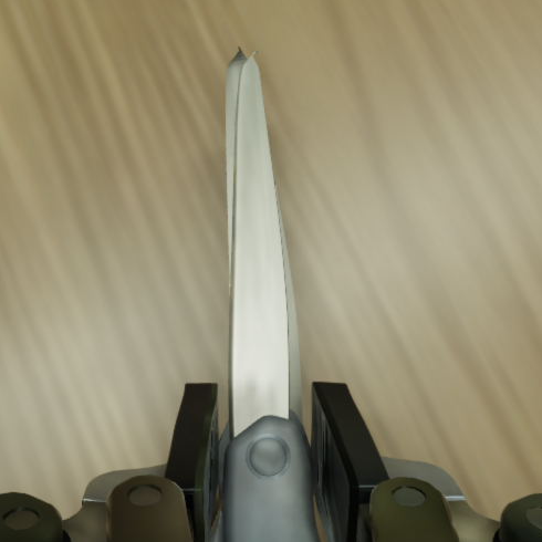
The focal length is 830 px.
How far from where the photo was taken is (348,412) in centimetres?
15.9

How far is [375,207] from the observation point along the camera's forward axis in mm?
233

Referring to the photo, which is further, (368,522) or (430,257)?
(430,257)

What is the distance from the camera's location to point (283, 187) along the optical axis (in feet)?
0.763

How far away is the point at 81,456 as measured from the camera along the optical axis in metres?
0.211

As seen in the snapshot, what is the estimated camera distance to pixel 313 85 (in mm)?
241

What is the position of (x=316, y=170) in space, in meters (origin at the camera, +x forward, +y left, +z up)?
(0.235, -0.013, 0.028)

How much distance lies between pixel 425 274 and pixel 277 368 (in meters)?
0.070

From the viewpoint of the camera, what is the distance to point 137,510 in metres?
0.123

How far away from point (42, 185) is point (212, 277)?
54mm

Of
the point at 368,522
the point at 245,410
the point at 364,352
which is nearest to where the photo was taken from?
the point at 368,522

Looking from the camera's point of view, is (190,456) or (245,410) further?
(245,410)

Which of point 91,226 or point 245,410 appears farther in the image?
point 91,226

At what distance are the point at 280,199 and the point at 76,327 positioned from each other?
6.5cm

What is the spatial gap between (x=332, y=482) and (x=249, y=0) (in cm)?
15.4

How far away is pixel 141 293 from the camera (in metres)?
0.222

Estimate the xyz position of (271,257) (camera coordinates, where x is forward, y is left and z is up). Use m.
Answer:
(0.183, 0.000, 0.003)

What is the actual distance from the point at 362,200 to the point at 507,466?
7.8 centimetres

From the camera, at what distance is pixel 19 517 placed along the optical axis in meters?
0.122

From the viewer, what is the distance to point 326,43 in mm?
245

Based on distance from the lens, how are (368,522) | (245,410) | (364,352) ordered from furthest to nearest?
(364,352) > (245,410) > (368,522)

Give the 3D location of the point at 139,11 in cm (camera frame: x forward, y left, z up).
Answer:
(24.3, 3.9, 7.8)

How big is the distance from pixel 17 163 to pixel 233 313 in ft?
0.293
